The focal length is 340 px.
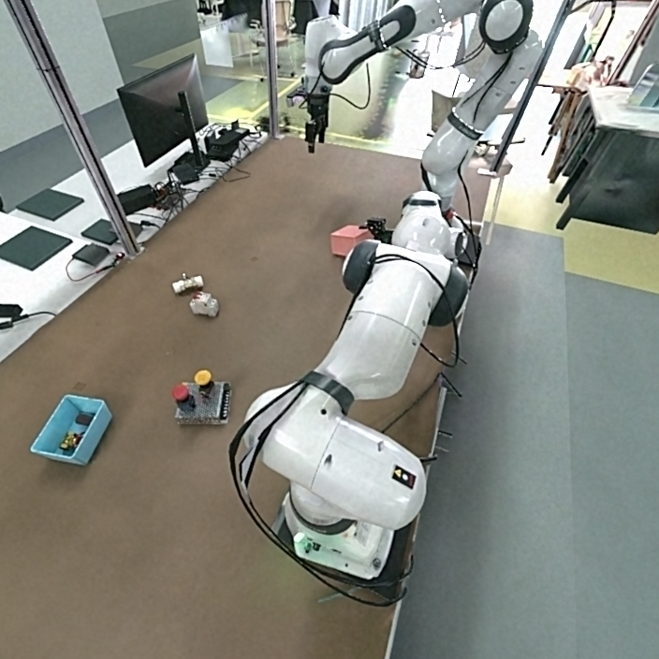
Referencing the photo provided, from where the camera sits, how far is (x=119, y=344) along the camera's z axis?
0.980 meters

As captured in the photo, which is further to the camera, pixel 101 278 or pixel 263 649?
pixel 101 278

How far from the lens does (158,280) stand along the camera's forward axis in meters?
1.163

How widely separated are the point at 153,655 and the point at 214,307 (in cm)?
80.9

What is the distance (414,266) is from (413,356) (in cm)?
12.8

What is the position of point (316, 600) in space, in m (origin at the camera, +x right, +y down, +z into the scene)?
(-0.029, 0.512, 0.654)

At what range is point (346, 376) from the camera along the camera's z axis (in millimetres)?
453

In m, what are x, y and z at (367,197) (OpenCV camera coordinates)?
(0.156, -0.593, 1.577)

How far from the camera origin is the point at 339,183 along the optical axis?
1.652 meters

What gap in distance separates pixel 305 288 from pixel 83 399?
28.64 inches

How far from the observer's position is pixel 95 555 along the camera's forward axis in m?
0.652

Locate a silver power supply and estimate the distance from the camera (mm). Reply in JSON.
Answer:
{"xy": [222, 397], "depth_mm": 865}

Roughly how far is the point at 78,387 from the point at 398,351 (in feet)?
2.951

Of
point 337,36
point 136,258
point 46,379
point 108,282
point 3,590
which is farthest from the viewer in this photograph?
point 136,258

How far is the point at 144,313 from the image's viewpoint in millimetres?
1064

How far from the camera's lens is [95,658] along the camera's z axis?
1.844 feet

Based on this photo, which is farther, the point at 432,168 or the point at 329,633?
the point at 432,168

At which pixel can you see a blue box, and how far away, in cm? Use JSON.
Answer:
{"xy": [89, 443], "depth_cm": 75.3}

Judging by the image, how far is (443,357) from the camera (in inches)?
41.01
